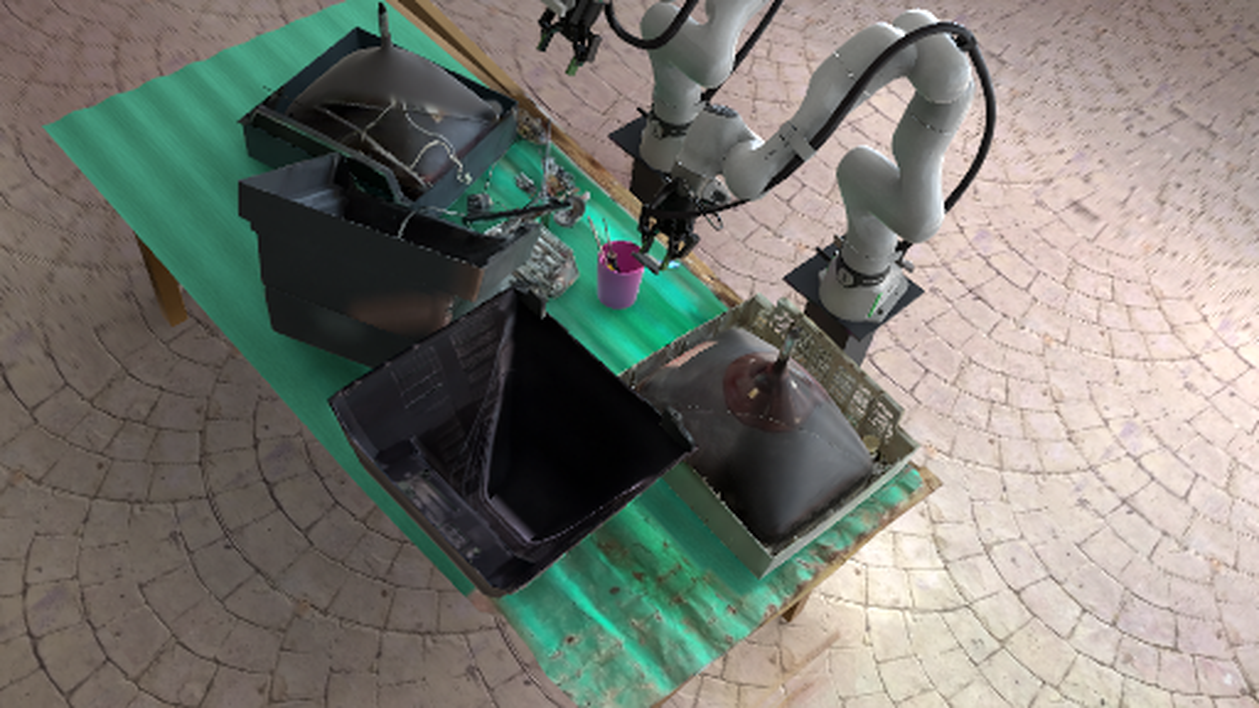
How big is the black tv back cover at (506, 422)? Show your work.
Real span ≈ 46.8 cm
Opposite edges: (434, 331), (594, 531)
Apparent span = sqrt((594 - 434)^2 + (531 - 331)^2) = 256 px
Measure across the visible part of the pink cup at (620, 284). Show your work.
Real span ≈ 15.3 cm
Opposite edges: (620, 240), (620, 309)
Apparent span = 309 - 240 = 69 px
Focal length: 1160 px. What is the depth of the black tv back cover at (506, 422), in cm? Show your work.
Distance = focal length * real span / apparent span = 1160 * 46.8 / 256 = 212.1 cm
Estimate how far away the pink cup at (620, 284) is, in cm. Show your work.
Distance = focal length * real span / apparent span = 1160 * 15.3 / 69 = 257.2 cm
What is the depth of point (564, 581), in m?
2.21
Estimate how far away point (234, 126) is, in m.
2.87
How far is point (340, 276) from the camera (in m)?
2.20
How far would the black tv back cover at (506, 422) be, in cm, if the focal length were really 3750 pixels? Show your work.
Distance = focal length * real span / apparent span = 3750 * 46.8 / 256 = 685.5 cm
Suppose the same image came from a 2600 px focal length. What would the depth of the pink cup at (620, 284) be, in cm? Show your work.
Distance = focal length * real span / apparent span = 2600 * 15.3 / 69 = 576.5 cm
